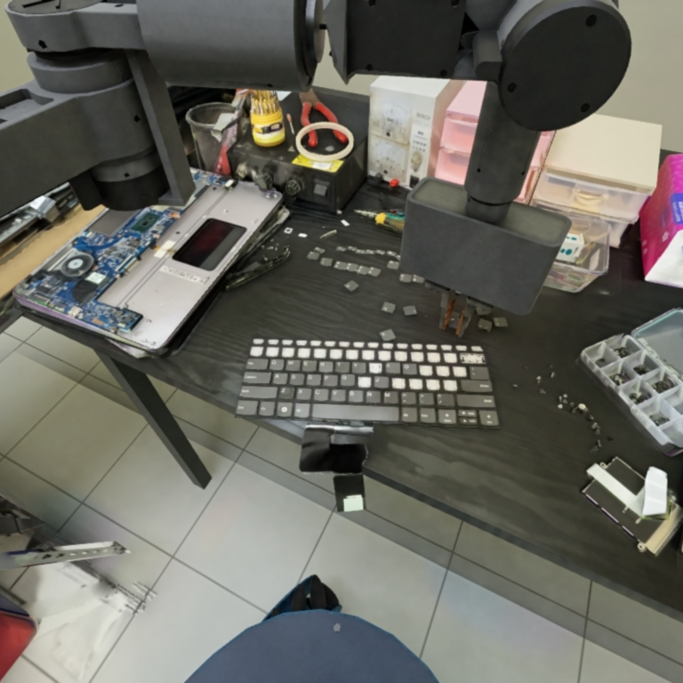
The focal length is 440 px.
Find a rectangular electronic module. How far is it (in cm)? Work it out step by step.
Location: (655, 524)
Opposite edges: (612, 521), (661, 471)
Size in pixels = √((661 − 612)² + (521 − 471)²) = 70 px
Real size ≈ 6.4 cm
Depth = focal length × real size ÷ size in pixels = 440 × 6.4 ÷ 70 = 40.2 cm
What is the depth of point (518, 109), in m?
0.24
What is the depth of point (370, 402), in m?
0.48
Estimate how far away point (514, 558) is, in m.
1.05
